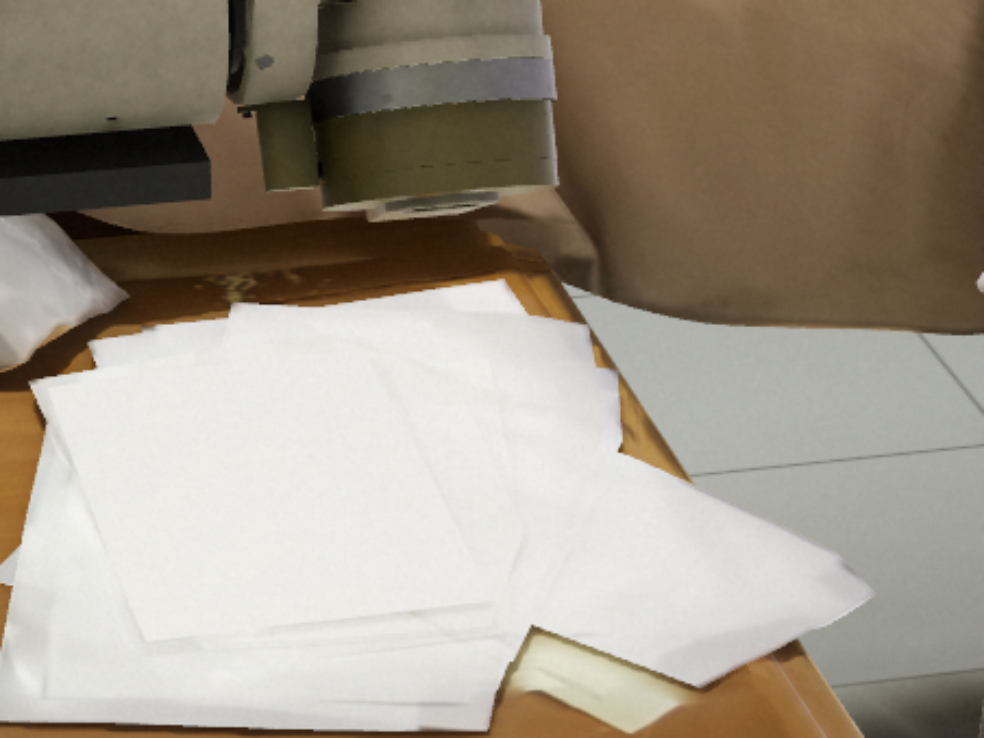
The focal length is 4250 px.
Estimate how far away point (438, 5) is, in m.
1.451
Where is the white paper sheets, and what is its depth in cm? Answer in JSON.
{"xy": [305, 510], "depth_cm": 222.6}
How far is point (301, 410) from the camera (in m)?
2.325
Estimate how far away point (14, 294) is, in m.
2.389
